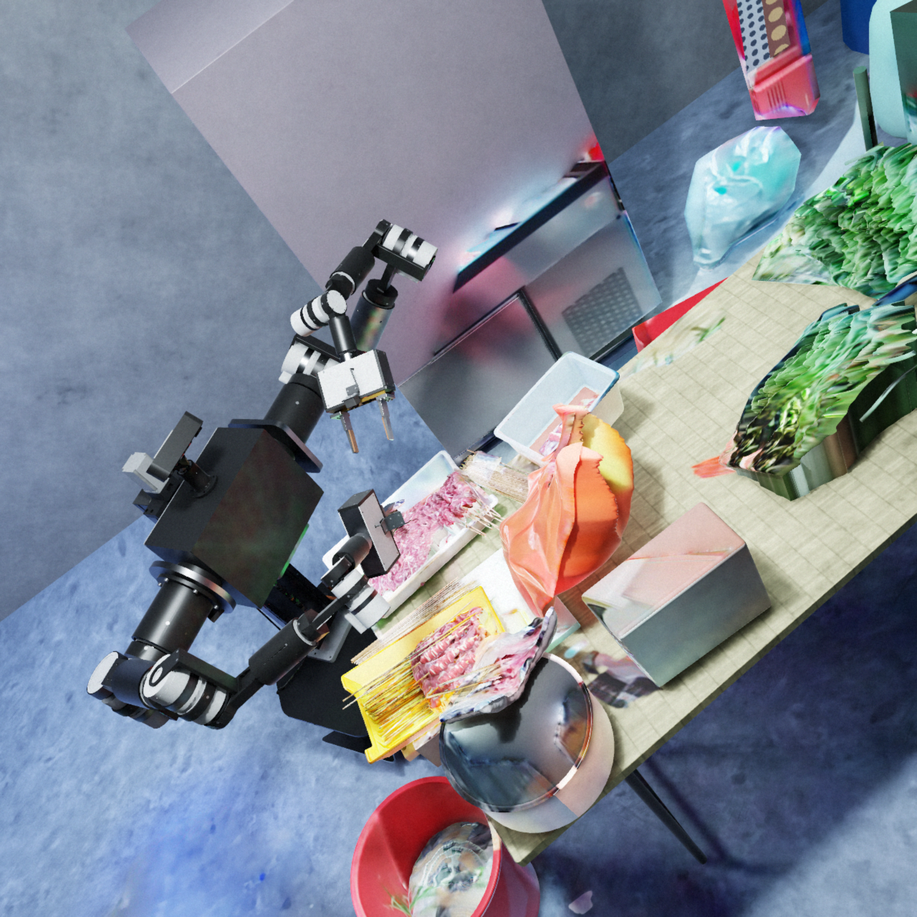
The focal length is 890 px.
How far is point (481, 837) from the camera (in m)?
2.180
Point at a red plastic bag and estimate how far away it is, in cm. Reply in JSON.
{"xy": [568, 505], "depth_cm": 154.5}
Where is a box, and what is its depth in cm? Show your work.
Location: (693, 603)
Edges: (619, 645), (746, 545)
Apparent size = √((746 - 619)² + (645 - 545)²) = 162 px
Actual size ≈ 26.5 cm
Distance from the camera = focal length · actual size / apparent size = 890 · 26.5 / 162 = 145.6 cm
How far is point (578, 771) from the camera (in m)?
1.439
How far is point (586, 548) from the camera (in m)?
1.588
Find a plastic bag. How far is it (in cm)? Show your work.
Location: (704, 257)
Edges: (703, 156), (761, 225)
Apparent size = √((761 - 703)² + (225 - 156)²) = 90 px
Actual size ≈ 33.9 cm
Distance from the camera = focal length · actual size / apparent size = 890 · 33.9 / 90 = 335.2 cm
